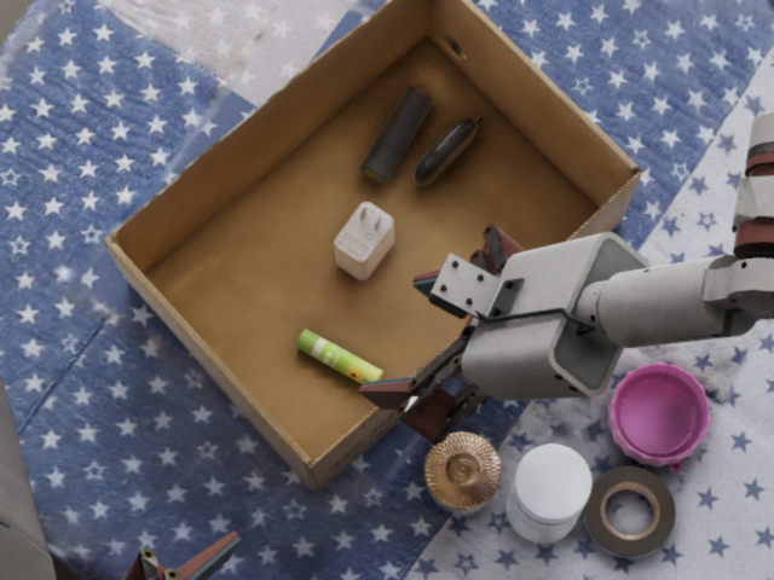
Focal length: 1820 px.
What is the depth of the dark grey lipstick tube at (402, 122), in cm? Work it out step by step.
True span ≈ 7.5 cm
Edge pixels: (370, 179), (422, 90)
Apparent span = √((422 − 370)² + (179 − 90)²) = 103 px
Depth = focal length × true span ÷ apparent span = 1820 × 7.5 ÷ 103 = 132.5 cm
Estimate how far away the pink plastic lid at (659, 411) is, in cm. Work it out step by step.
True span ≈ 7.2 cm
Edge pixels: (641, 463), (676, 365)
Apparent span = √((676 − 641)² + (463 − 365)²) = 104 px
Depth = focal length × true span ÷ apparent span = 1820 × 7.2 ÷ 104 = 126.0 cm
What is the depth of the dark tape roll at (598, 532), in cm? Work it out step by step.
True span ≈ 6.3 cm
Edge pixels: (614, 555), (646, 470)
Apparent span = √((646 − 614)² + (555 − 470)²) = 91 px
Depth = focal length × true span ÷ apparent span = 1820 × 6.3 ÷ 91 = 126.0 cm
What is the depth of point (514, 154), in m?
1.317
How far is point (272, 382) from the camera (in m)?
1.272
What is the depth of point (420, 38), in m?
1.339
